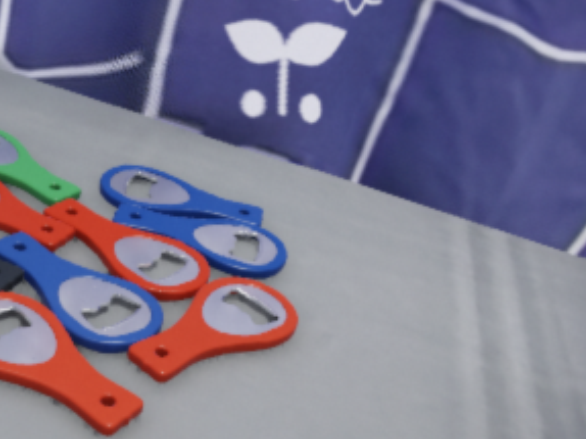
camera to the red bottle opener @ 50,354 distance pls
35.0 centimetres.

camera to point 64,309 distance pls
37.7 centimetres.

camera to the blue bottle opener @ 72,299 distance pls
38.6 centimetres.

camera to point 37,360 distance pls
34.5 centimetres.

